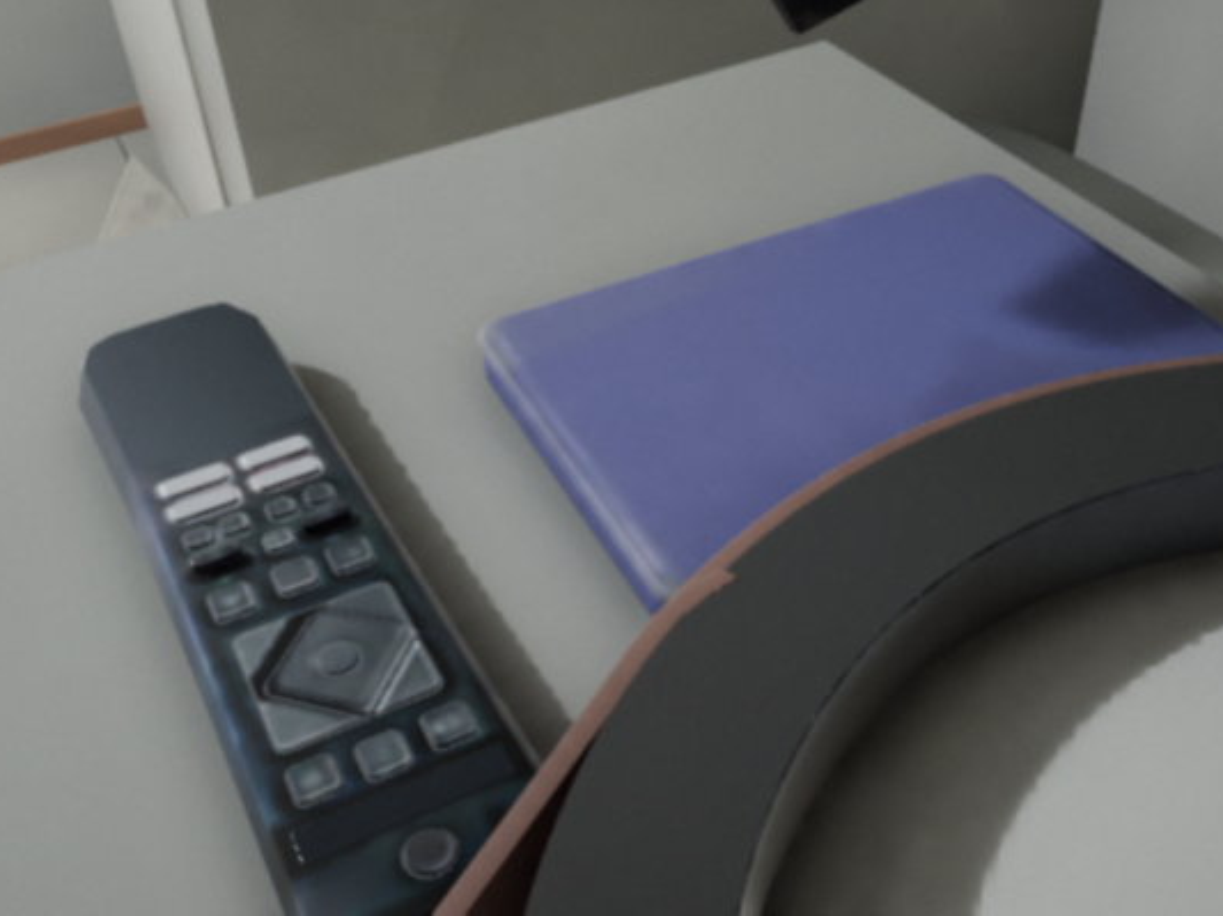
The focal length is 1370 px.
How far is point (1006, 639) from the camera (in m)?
0.26
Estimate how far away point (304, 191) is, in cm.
43.6
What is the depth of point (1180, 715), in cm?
24.0
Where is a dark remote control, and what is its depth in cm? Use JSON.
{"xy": [221, 508], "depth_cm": 29.2}
